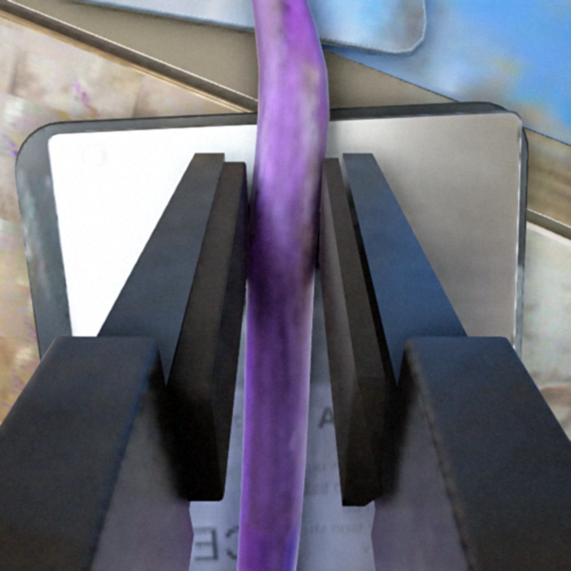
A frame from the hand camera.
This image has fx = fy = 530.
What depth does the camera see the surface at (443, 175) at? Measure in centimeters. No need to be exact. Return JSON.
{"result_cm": 8}

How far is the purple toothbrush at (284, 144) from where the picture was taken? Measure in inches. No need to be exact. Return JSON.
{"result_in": 3}

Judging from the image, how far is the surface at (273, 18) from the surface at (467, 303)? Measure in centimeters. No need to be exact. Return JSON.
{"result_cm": 5}

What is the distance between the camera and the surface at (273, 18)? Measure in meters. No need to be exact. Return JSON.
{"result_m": 0.07}

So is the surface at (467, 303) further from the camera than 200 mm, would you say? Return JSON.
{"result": false}

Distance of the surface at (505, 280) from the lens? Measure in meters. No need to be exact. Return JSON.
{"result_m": 0.08}

